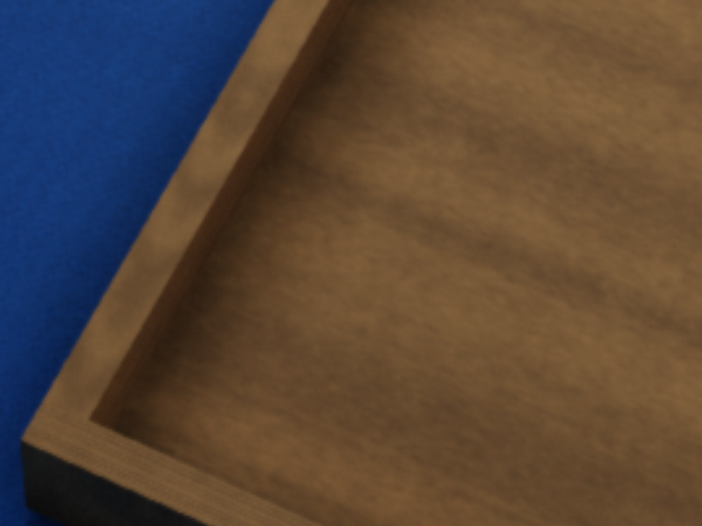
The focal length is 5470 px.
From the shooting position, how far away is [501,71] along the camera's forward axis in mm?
923

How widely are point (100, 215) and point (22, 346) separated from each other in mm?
28

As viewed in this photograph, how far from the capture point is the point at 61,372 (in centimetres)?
87.5

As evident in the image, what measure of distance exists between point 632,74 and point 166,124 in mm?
79

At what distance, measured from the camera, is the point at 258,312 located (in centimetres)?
90.0

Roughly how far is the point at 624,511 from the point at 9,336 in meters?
0.107

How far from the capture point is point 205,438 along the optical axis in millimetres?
889

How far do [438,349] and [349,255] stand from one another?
0.89 inches

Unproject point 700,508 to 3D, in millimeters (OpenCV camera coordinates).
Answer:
(57, 40, 885)

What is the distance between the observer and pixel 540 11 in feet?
3.046

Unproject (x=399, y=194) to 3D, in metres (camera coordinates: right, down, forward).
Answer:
(0.008, -0.011, 0.911)

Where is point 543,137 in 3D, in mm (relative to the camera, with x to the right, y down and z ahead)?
(32, -21, 917)

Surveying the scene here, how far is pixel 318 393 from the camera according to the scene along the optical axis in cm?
89.4

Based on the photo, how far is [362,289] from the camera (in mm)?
903

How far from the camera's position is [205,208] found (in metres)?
0.890

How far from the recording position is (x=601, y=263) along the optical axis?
90.6 cm
